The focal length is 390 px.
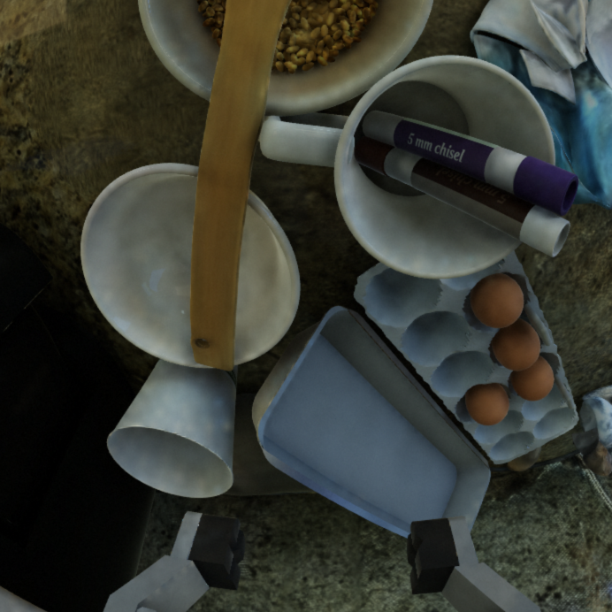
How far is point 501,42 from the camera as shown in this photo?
0.533 feet

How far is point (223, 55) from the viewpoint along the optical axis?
0.424ft

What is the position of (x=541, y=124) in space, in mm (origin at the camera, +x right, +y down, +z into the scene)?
(94, -71, 122)

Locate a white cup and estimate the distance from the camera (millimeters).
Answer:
[183, 419], 220 millimeters

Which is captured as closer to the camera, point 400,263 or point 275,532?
point 400,263

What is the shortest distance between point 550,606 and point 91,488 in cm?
45.7

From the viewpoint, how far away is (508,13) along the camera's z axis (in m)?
0.147

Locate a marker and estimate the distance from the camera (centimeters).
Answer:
[424, 179], 16.8 centimeters

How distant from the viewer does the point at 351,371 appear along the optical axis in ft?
0.931

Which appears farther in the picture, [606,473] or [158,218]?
[606,473]

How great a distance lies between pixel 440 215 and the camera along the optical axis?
197 millimetres

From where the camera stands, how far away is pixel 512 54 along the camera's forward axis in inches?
6.52

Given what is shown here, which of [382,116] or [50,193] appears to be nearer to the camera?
[382,116]

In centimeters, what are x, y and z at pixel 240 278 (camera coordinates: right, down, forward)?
(-4.4, -1.8, 25.6)

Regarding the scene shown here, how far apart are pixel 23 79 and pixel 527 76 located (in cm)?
33.8

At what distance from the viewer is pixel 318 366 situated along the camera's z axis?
10.42 inches

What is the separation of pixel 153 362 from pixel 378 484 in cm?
22.0

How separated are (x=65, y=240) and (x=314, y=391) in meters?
0.222

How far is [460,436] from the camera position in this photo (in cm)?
32.0
